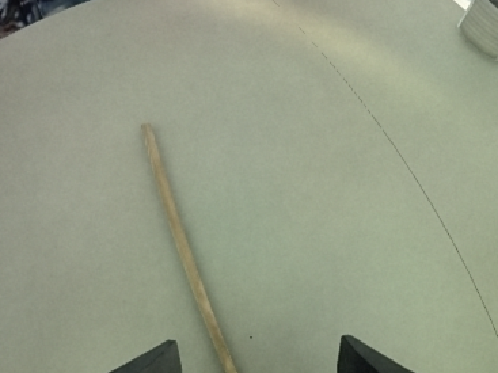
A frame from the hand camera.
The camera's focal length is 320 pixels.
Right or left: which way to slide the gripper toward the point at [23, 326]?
left
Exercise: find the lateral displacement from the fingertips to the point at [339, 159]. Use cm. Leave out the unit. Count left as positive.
-6.1
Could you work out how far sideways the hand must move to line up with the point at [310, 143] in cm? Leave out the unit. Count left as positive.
-3.7
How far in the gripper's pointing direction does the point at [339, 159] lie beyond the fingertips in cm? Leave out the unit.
17.9
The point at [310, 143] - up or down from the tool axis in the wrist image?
up
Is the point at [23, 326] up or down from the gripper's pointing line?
down
